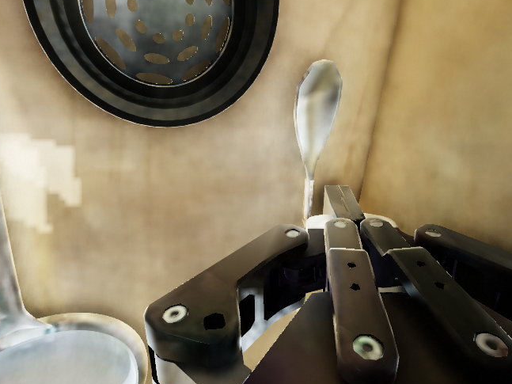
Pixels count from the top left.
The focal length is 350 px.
up or down, tool frame, gripper line to point (358, 173), how far
Answer in millimeters. Count up as positive.

12

Ignoring left-right and up-down, how far ahead of the fingers along the gripper's pointing direction is point (358, 173) in millimeters?

9

To center the gripper on point (358, 173), go left or right?

right

